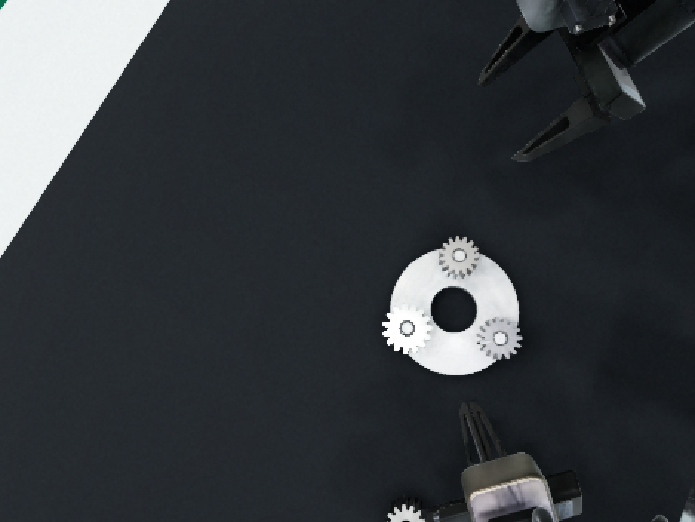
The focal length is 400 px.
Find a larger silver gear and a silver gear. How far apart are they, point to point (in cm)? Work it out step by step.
Larger silver gear: pixel (420, 335), depth ≈ 40.1 cm
Silver gear: pixel (491, 326), depth ≈ 40.1 cm
Difference across the image ≈ 7.1 cm
Depth difference = 40.1 - 40.1 = 0.0 cm
Total distance = sqrt(difference across the image^2 + depth difference^2) = sqrt(7.1^2 + 0.0^2) = 7.1 cm
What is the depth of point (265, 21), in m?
0.539
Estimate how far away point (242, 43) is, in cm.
53.4
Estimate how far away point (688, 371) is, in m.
0.411
